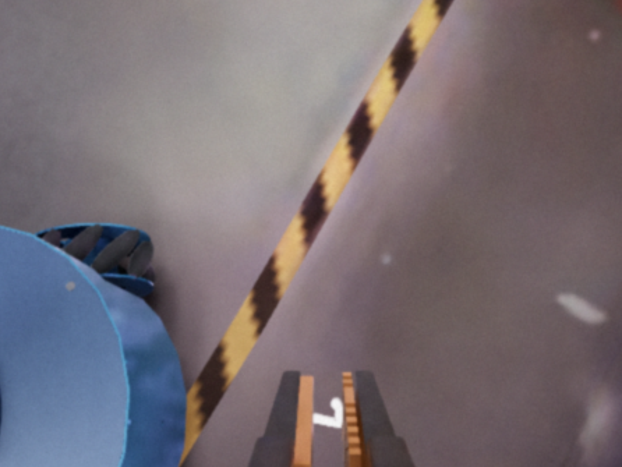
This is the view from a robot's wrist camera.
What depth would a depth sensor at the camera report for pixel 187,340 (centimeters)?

104.5 centimeters

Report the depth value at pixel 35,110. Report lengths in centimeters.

121.2 centimeters

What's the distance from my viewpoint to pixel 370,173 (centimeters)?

108.7 centimeters

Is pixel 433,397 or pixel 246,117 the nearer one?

pixel 433,397

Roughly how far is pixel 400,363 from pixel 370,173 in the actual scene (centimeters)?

32.2 centimeters

